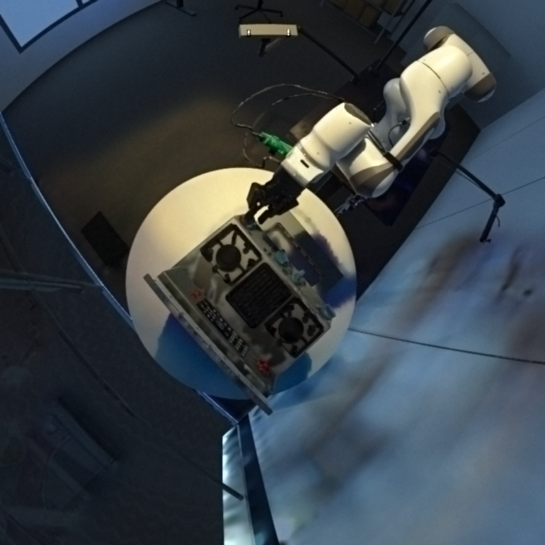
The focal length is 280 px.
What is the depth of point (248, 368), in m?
0.561
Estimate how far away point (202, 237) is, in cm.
100.6
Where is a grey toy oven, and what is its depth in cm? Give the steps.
Position in the image: (249, 305)
Endpoints: (208, 236), (306, 350)
Apparent size = sqrt((306 - 208)**2 + (350 - 236)**2) = 150 px
Real size ~ 36.5 cm
Depth = focal length * real size / apparent size = 280 * 36.5 / 150 = 68.1 cm
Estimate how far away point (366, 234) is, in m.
2.321
